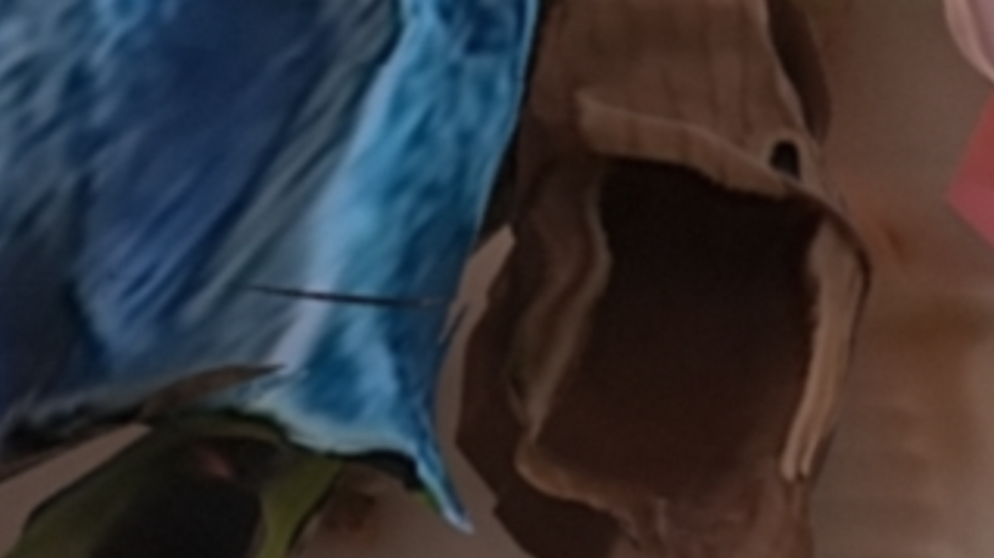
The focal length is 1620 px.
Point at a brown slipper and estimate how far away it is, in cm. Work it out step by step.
Location: (659, 285)
Opposite edges: (514, 244), (872, 295)
Span in the image = sqrt((872 - 514)^2 + (295 - 244)^2) = 362 px
Physical span: about 9.0 cm
Depth = focal length * physical span / span in the image = 1620 * 9.0 / 362 = 40.3 cm
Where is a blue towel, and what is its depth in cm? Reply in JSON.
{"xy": [160, 1], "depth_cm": 23.4}
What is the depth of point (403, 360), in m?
0.277
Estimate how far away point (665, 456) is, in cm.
38.1
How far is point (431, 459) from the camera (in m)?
0.289
